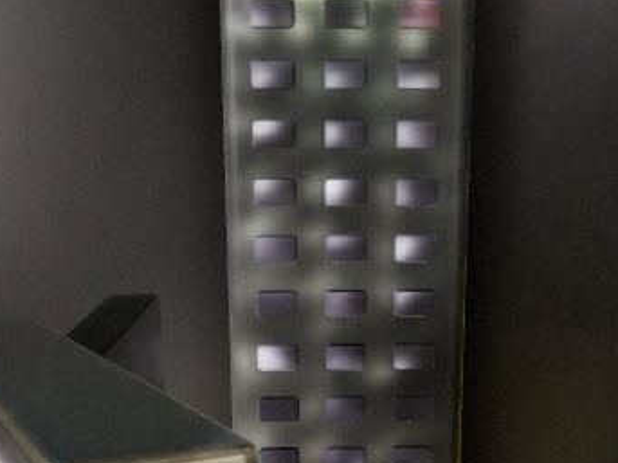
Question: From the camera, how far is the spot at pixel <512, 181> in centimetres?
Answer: 19.2

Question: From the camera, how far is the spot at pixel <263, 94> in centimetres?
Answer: 16.7

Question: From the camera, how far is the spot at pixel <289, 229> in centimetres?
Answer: 17.3

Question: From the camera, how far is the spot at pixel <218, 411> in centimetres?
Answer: 20.4

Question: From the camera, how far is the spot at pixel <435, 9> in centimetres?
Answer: 16.3

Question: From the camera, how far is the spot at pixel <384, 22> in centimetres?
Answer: 16.4

